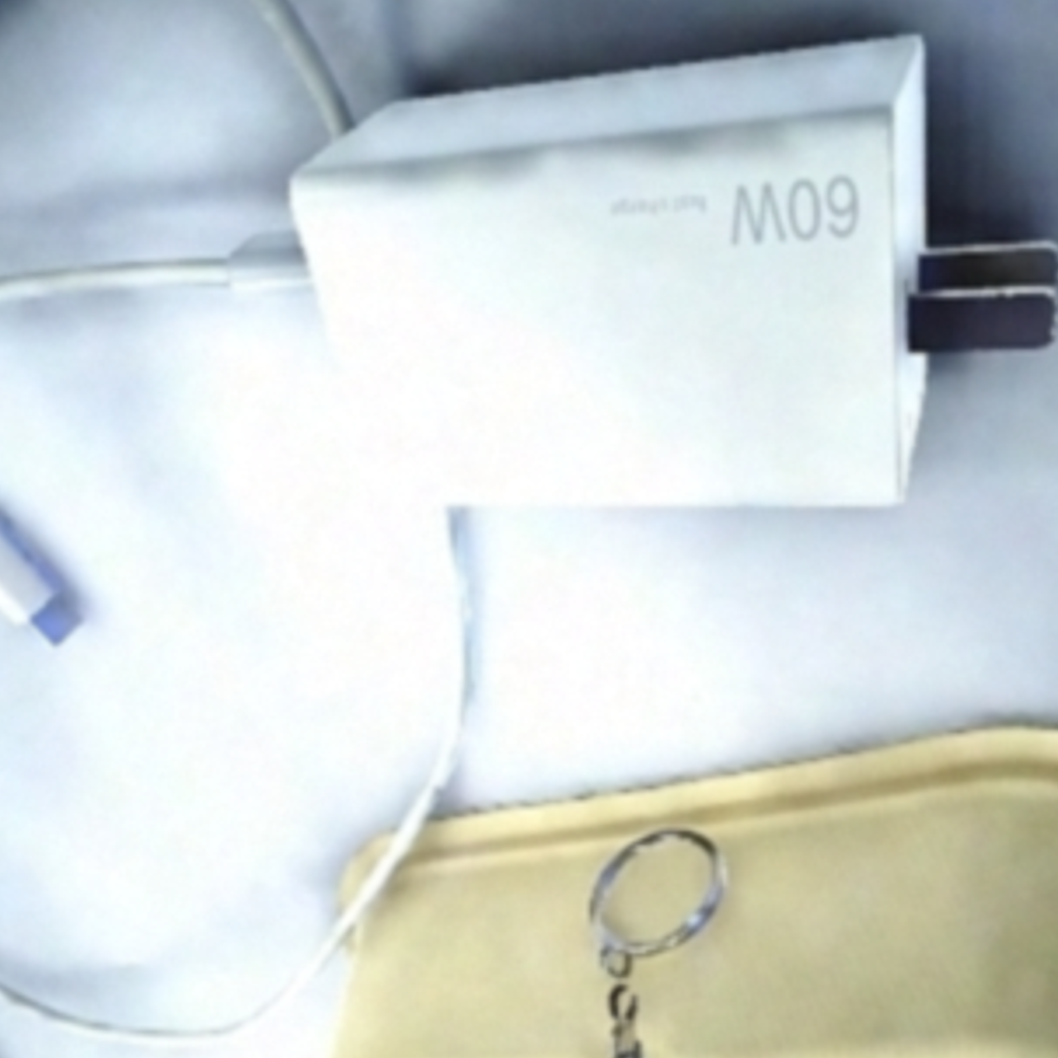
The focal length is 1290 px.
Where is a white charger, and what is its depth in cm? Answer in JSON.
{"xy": [686, 316], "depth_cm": 13.8}
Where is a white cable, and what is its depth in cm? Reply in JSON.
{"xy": [190, 277], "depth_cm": 17.0}
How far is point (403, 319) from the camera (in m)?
0.148
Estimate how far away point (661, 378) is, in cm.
14.3
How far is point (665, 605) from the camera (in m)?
0.203
